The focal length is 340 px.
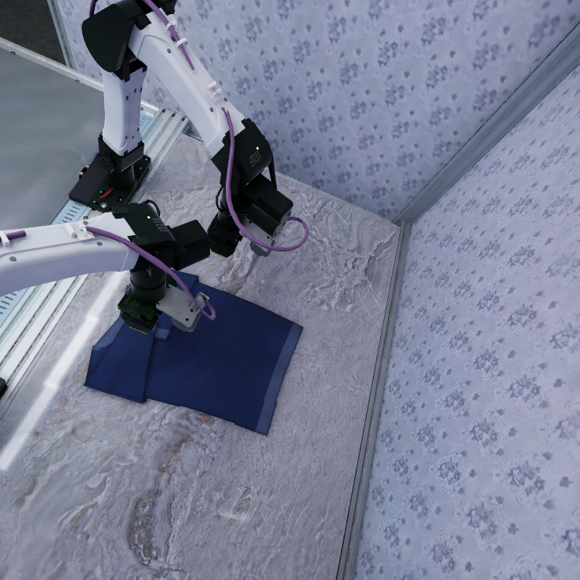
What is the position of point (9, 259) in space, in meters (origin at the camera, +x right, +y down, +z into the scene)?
(-0.271, -0.028, 0.308)

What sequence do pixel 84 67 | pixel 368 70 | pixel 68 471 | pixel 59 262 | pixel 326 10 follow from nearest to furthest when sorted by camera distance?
1. pixel 59 262
2. pixel 68 471
3. pixel 326 10
4. pixel 368 70
5. pixel 84 67

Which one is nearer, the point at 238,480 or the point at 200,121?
the point at 200,121

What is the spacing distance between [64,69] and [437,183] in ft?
3.590

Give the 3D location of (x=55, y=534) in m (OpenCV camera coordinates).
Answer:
(-0.401, 0.417, 0.523)

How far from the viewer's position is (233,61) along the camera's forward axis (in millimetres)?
845

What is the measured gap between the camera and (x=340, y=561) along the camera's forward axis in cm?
64.0

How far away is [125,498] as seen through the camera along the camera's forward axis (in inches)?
22.60

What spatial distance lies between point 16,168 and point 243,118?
639mm

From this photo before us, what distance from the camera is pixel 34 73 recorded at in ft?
2.995

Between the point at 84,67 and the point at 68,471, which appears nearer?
the point at 68,471

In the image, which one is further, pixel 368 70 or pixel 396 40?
pixel 368 70

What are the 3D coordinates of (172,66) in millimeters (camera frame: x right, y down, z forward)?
(-163, -303, 469)

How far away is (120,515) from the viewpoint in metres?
0.561

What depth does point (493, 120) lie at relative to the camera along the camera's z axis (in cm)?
78.8

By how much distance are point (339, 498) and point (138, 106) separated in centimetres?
86.0

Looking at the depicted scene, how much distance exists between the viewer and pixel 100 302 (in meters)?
0.709

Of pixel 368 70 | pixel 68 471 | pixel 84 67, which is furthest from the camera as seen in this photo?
pixel 84 67

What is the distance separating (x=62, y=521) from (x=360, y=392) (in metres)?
0.639

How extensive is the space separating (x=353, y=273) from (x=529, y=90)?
50.0 cm

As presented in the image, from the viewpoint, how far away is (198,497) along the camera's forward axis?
610 millimetres

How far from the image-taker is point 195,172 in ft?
3.057

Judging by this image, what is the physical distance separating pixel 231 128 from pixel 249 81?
0.475 metres
